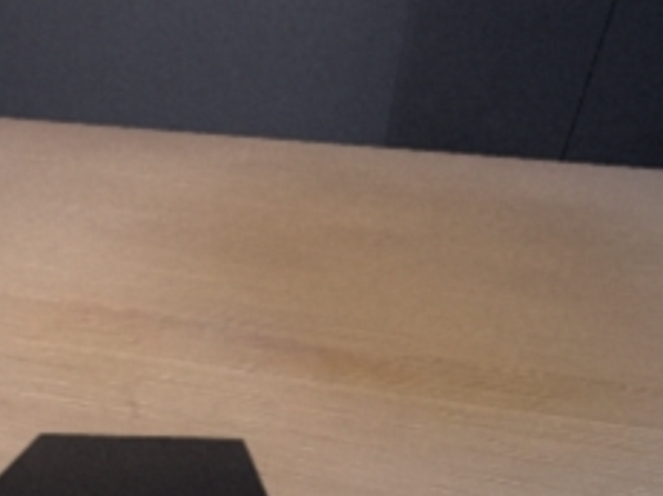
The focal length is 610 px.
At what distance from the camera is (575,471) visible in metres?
0.21

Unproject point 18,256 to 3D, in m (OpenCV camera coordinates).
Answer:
(-0.165, 0.005, 0.285)

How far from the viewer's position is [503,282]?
324mm

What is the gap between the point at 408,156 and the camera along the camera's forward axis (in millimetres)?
483

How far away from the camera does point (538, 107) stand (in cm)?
187.8

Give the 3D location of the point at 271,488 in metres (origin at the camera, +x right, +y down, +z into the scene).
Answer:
(-0.022, 0.075, 0.184)

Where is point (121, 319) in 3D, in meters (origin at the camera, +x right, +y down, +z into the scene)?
(-0.095, 0.032, 0.250)

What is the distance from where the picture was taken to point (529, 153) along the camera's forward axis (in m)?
1.94

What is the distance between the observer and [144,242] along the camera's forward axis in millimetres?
316

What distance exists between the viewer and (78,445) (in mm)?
123

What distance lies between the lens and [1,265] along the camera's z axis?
276 millimetres

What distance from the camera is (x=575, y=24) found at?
5.861 ft
